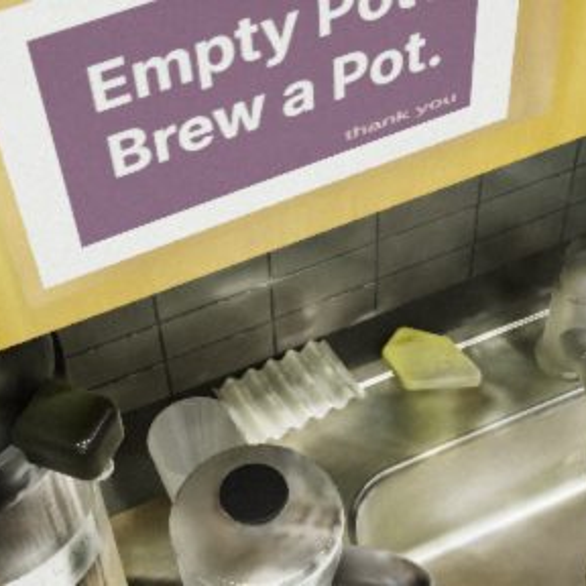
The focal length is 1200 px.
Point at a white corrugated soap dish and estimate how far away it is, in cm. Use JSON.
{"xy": [296, 385], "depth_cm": 102.2}
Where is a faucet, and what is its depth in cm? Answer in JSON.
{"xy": [568, 340], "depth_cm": 96.1}
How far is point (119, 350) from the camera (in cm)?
95.9
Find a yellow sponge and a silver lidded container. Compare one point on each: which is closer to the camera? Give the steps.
Yellow sponge: at (409, 363), depth ~ 102.4 cm
Silver lidded container: at (291, 534), depth ~ 68.5 cm
Depths: 68.5 < 102.4
Answer: silver lidded container
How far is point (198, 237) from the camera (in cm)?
46.2
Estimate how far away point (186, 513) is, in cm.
70.1
